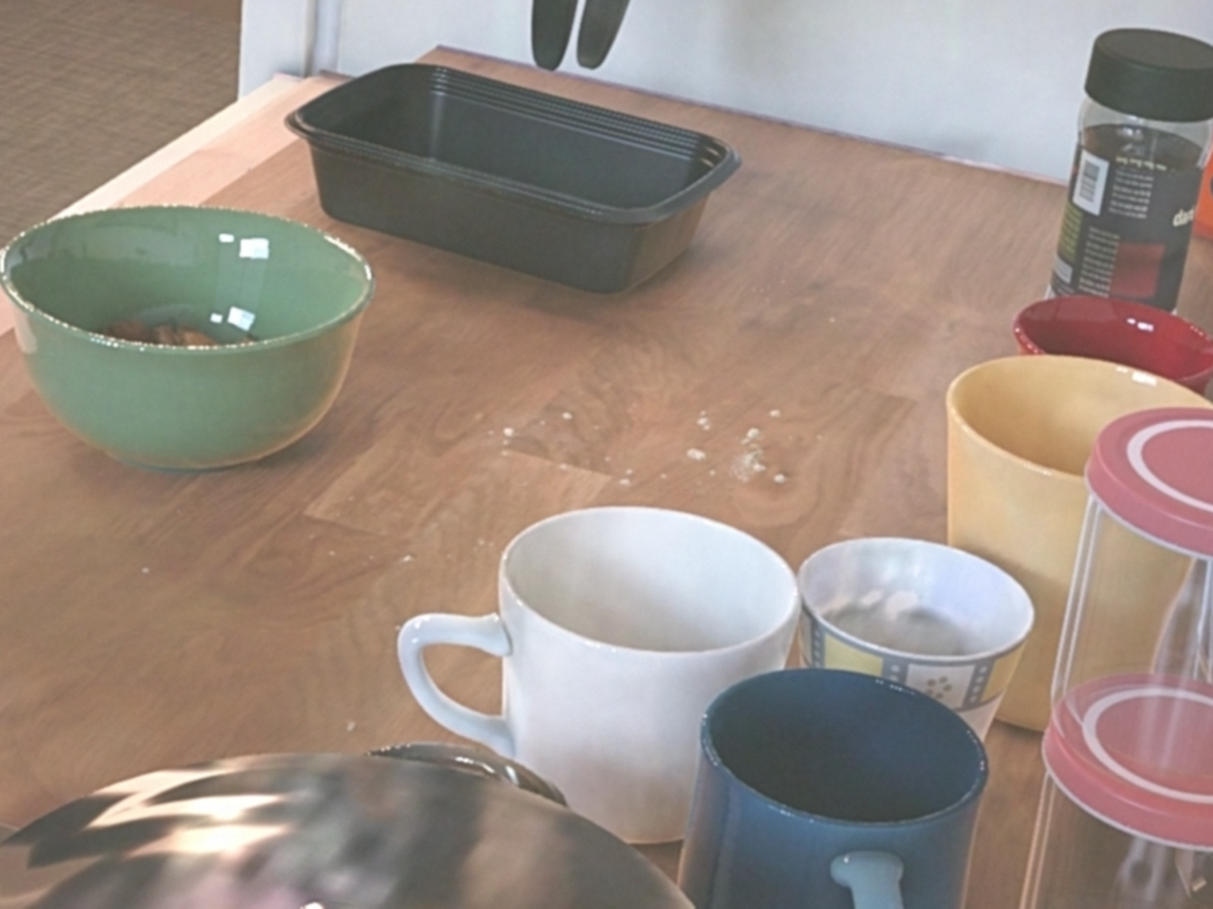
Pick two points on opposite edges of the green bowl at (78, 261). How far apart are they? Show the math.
Physical size ≈ 13.7 cm
Edge pixels: (17, 339), (356, 339)
Size in the image = 356 - 17 = 339 px
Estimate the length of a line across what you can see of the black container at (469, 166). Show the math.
Physical size ≈ 22.0 cm
Edge pixels: (283, 118), (697, 226)
Size in the image = √((697 - 283)² + (226 - 118)²) = 428 px
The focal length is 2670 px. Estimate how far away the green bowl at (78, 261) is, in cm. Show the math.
Depth = focal length · physical size / size in the image = 2670 · 13.7 / 339 = 107.9 cm
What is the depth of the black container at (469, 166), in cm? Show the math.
Depth = focal length · physical size / size in the image = 2670 · 22.0 / 428 = 137.2 cm
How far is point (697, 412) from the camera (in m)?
1.236
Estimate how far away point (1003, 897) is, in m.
0.915
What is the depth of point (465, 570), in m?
1.077
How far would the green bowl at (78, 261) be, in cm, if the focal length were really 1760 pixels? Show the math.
Depth = focal length · physical size / size in the image = 1760 · 13.7 / 339 = 71.1 cm
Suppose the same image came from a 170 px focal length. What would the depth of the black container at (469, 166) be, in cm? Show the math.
Depth = focal length · physical size / size in the image = 170 · 22.0 / 428 = 8.7 cm
